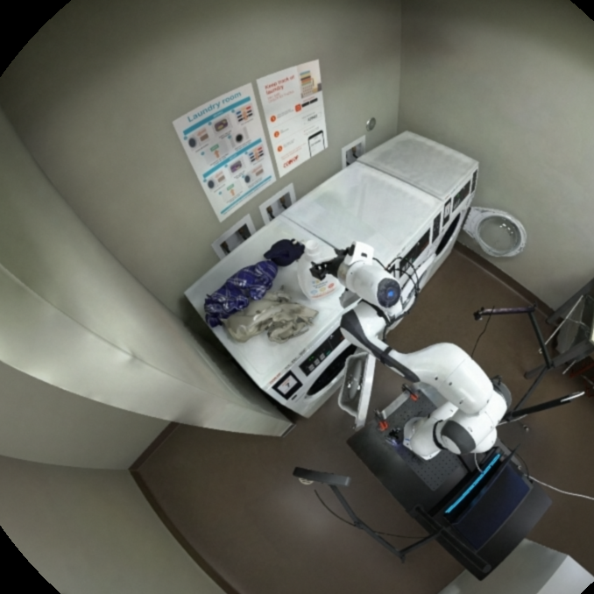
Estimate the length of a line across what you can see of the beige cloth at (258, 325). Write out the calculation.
Physical span ≈ 30.9 cm
Opposite edges: (234, 338), (301, 304)
Span in the image = √((301 - 234)² + (338 - 304)²) = 75 px
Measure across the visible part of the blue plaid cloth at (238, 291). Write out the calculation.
Physical span ≈ 37.7 cm
Opposite edges: (205, 314), (277, 266)
Span in the image = √((277 - 205)² + (314 - 266)²) = 87 px
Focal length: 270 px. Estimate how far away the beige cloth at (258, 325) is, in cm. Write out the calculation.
Depth = focal length · physical span / span in the image = 270 · 30.9 / 75 = 111.2 cm
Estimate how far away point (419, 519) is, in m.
0.94
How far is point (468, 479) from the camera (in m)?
0.95
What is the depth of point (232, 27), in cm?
64.1
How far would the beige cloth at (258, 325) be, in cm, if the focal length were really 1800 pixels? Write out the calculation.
Depth = focal length · physical span / span in the image = 1800 · 30.9 / 75 = 741.6 cm
